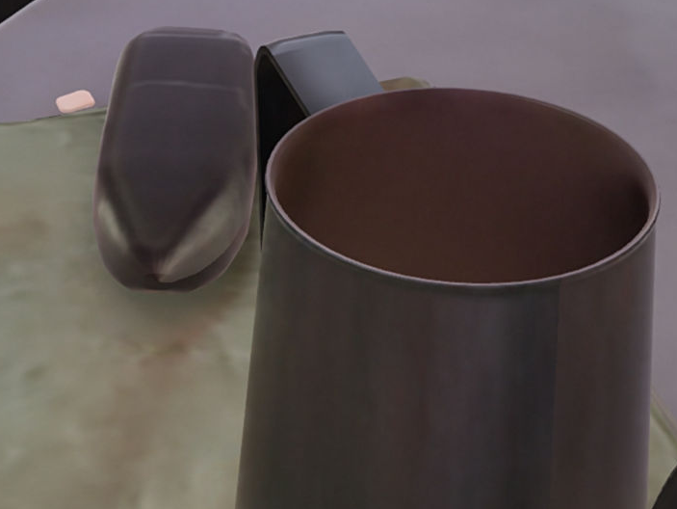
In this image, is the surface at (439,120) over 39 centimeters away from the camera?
yes
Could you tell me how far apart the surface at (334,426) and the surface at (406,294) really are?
3.3 centimeters
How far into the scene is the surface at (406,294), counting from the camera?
51.4 centimeters
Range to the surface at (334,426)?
53.3 centimeters
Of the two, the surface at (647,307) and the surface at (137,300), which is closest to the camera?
the surface at (647,307)
